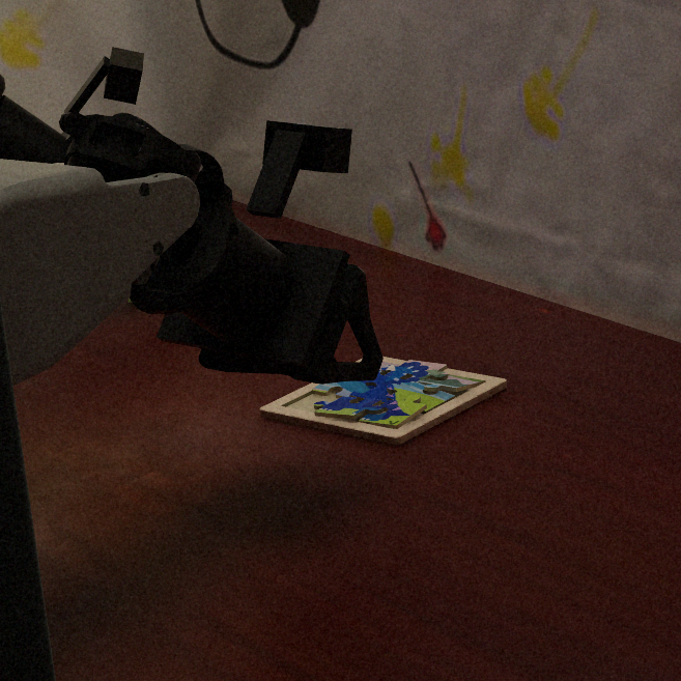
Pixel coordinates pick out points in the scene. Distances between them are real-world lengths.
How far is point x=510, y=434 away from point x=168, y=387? Around 0.8 ft, point to point.
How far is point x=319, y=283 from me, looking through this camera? It's roughly 4.3 ft from the lens.
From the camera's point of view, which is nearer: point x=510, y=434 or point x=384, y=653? Point x=384, y=653 is in front.
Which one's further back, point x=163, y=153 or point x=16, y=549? Point x=163, y=153, it's more distant.
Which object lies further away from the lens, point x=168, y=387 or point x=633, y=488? That's point x=168, y=387.
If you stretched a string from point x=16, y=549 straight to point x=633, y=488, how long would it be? About 2.0 ft.
